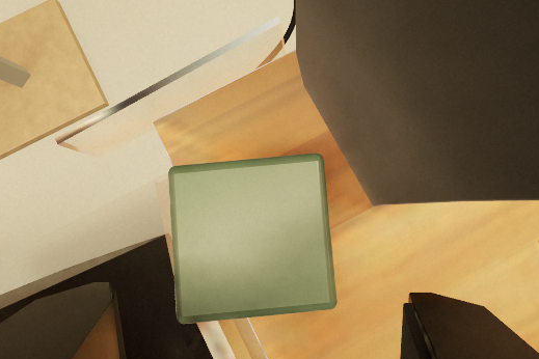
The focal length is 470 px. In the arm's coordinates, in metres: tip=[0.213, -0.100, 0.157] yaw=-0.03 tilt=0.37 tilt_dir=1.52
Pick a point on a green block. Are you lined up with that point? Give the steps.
Green block: pixel (225, 271)
Spot straight below the gripper: (283, 274)
Offset right in the image ≈ -0.008 m
Offset up in the image ≈ 0.010 m
Image right, in the arm's axes = (cos(yaw), sin(yaw)) = (cos(-0.03), sin(-0.03)) = (1.000, -0.030)
Image up, in the arm's axes = (-sin(yaw), cos(yaw)) = (0.030, 1.000)
Move = offset right · image right + offset up · image up = -0.008 · (1.000, -0.030) + 0.010 · (0.030, 1.000) = (-0.008, 0.010) m
New position = tip + move = (0.213, -0.100) + (-0.008, 0.010) = (0.205, -0.090) m
Length of the move = √((-0.008)² + 0.010²) = 0.013 m
Lined up (within 0.02 m)? 0.013 < 0.02, so yes
